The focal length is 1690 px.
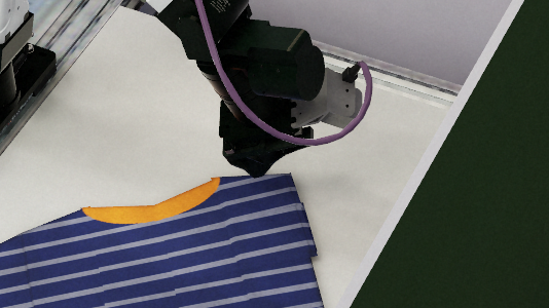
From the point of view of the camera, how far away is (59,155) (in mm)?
1986

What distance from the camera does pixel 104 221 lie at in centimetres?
190.8

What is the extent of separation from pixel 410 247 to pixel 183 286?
112.4 centimetres

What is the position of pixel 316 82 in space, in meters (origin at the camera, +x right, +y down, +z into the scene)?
(0.042, -0.073, 1.730)

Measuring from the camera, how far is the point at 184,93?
2.049 meters

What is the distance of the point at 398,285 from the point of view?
2.409ft

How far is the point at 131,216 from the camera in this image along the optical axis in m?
1.912

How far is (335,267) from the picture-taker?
1861mm

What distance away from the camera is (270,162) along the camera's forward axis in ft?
6.157

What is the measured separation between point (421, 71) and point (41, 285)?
0.572 metres

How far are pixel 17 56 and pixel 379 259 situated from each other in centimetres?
143.0

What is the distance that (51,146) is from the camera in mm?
1996

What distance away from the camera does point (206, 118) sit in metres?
2.020

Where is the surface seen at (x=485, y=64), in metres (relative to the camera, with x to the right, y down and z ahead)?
(0.094, -0.040, 0.760)

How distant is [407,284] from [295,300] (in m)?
1.081

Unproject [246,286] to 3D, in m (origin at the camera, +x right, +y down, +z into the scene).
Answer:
(-0.031, 0.144, 1.838)

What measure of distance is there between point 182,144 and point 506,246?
108.2 centimetres
